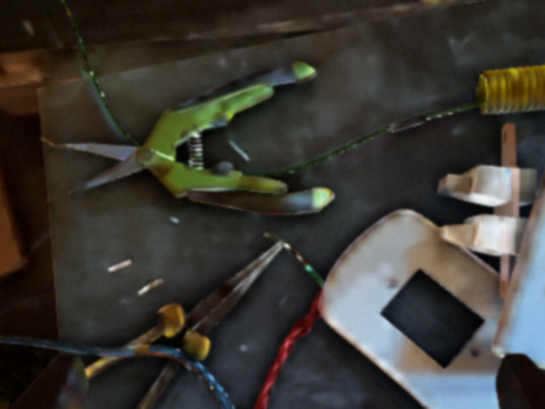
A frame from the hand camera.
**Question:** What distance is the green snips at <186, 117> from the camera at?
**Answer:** 36.0 cm.

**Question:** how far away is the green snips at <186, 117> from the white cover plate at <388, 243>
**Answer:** 13.8 cm.

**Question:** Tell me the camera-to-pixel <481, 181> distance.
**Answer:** 33.0 cm.

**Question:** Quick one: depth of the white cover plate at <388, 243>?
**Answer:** 34.8 cm.

